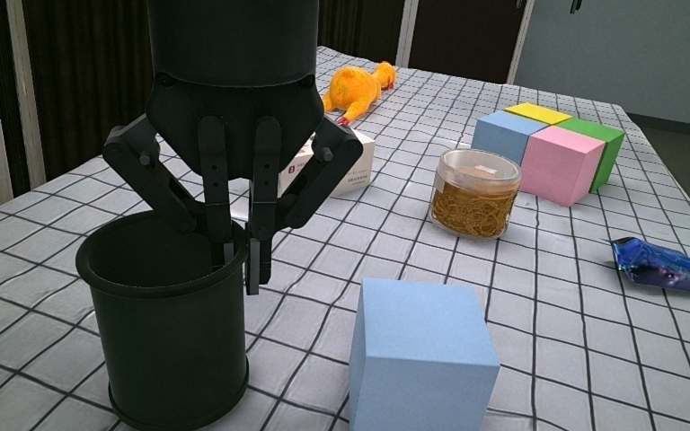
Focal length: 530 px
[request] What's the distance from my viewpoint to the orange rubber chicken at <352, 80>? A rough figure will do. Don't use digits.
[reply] thirty-three inches
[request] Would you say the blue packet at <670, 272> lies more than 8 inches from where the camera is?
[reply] yes
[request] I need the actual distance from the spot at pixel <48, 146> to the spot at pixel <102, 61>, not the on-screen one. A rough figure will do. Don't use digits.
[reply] nine inches
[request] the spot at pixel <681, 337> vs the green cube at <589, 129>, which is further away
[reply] the green cube at <589, 129>
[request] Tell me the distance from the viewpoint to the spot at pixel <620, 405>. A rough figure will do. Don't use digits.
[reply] fourteen inches
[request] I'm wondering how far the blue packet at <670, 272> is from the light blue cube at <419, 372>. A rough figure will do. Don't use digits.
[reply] thirteen inches
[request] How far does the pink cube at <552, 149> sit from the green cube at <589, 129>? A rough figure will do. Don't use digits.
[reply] four inches
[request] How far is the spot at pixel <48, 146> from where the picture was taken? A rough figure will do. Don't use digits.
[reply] forty-five inches
